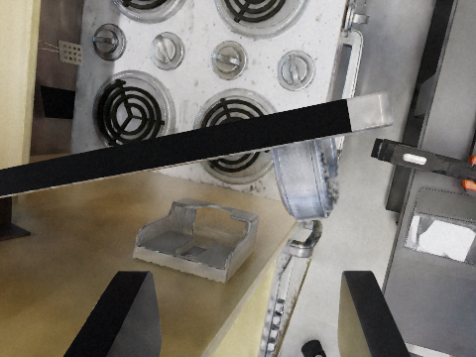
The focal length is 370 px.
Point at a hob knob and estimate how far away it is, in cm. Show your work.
Position in the image: (169, 53)
Endpoints: (153, 45), (176, 54)
Size in pixels = sqrt((176 - 153)**2 + (54 - 45)**2) = 25 px
Actual size ~ 3.6 cm
Distance = focal length * actual size / size in pixels = 370 * 3.6 / 25 = 53.3 cm
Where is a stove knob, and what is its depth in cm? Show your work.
Position in the image: (291, 72)
Endpoints: (287, 81), (302, 58)
Size in pixels = sqrt((302 - 287)**2 + (81 - 58)**2) = 27 px
Actual size ~ 3.5 cm
Distance = focal length * actual size / size in pixels = 370 * 3.5 / 27 = 48.0 cm
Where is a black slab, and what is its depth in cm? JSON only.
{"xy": [299, 138], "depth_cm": 9.9}
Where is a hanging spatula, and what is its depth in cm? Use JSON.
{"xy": [59, 46], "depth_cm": 46.0}
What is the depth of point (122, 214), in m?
0.35
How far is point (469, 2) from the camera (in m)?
0.32
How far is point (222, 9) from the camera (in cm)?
50.0
